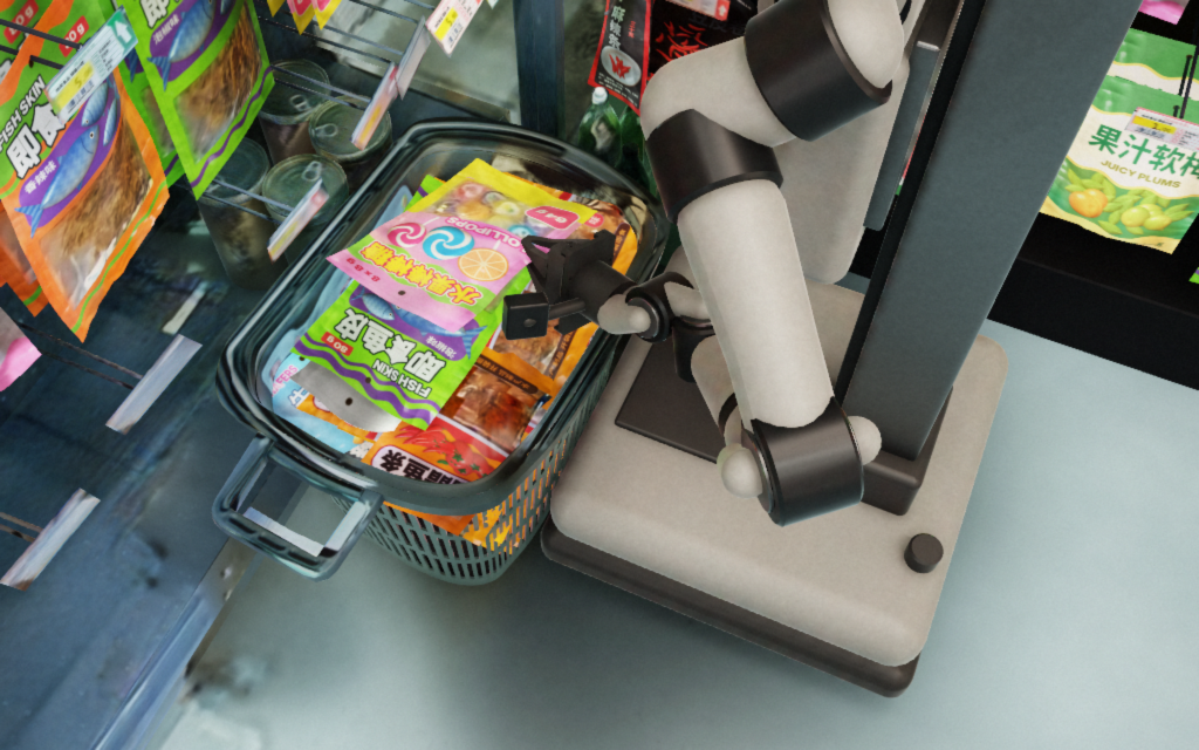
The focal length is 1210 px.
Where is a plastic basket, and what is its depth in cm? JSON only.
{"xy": [364, 212], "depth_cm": 141.1}
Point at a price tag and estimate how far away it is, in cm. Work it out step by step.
Location: (364, 128)
Edge pixels: (357, 147), (395, 76)
Span in the image = √((395 - 357)² + (147 - 76)²) = 81 px
Actual span ≈ 9.3 cm
Distance = focal length × actual span / span in the image = 1210 × 9.3 / 81 = 138.9 cm
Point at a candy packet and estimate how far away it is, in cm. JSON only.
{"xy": [447, 272], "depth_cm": 122.9}
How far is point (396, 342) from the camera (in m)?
1.354
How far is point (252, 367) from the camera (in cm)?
130.5
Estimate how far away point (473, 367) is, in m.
1.366
